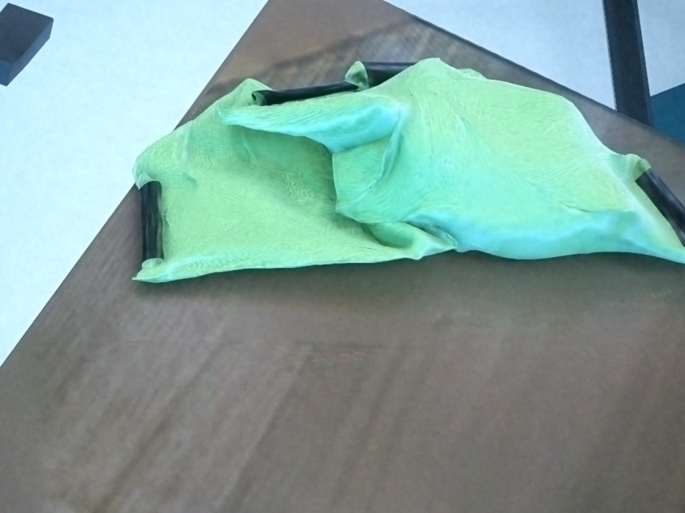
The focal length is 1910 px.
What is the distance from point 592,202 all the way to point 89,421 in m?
0.26

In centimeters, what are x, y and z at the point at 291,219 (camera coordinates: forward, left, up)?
(85.9, 2.3, 1.7)

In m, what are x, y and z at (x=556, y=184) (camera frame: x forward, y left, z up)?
(0.868, -0.097, 0.032)

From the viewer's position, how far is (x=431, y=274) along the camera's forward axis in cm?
87.4

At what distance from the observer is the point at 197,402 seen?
2.565 feet

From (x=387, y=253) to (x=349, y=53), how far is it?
16.1 cm

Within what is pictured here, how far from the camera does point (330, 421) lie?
79.5cm

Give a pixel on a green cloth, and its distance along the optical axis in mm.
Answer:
[282,154], 894 mm

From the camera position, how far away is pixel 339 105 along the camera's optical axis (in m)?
0.85

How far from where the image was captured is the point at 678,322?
0.90 meters

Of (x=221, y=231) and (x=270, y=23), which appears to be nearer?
(x=221, y=231)

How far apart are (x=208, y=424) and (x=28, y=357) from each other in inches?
3.06

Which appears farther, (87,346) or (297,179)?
(297,179)

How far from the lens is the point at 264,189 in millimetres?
872

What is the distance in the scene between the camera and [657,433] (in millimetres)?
844

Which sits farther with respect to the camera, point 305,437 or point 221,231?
point 221,231

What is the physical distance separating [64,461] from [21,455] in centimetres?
1.7

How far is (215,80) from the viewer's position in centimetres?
92.6
